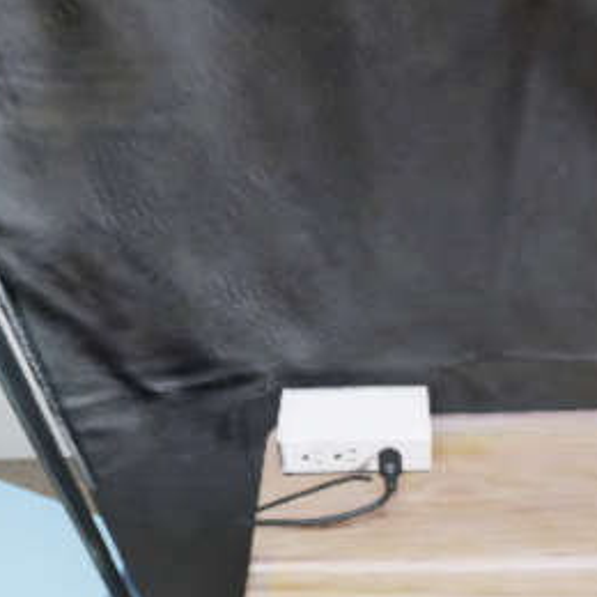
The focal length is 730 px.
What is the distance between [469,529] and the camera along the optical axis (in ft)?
2.00

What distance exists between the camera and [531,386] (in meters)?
0.70

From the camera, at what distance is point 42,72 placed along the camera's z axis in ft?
1.64

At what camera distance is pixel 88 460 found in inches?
31.10

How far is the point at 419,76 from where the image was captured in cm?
48.8

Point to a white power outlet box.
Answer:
(306,423)

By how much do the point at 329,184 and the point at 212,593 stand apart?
0.61 m

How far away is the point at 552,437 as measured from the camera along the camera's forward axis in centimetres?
68.2

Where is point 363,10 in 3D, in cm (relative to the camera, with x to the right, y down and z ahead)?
(4.3, -17.8, 46.2)

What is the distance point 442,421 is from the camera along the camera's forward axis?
28.08 inches

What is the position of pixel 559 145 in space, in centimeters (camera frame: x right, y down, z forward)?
(19.0, -11.0, 51.7)

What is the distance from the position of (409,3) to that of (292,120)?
0.11m

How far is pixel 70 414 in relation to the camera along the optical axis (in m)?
0.74
